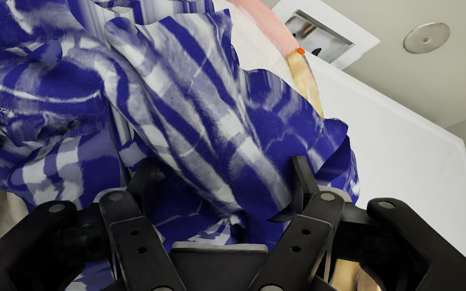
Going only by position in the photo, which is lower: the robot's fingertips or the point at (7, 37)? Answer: the robot's fingertips
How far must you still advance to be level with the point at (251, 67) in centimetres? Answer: 28.7 centimetres
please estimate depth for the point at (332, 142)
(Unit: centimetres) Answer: 19.8 centimetres
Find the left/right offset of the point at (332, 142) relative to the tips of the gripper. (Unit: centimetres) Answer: 5.6 centimetres right
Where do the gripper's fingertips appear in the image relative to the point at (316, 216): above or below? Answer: above
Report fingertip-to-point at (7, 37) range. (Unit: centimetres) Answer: 12.1 centimetres
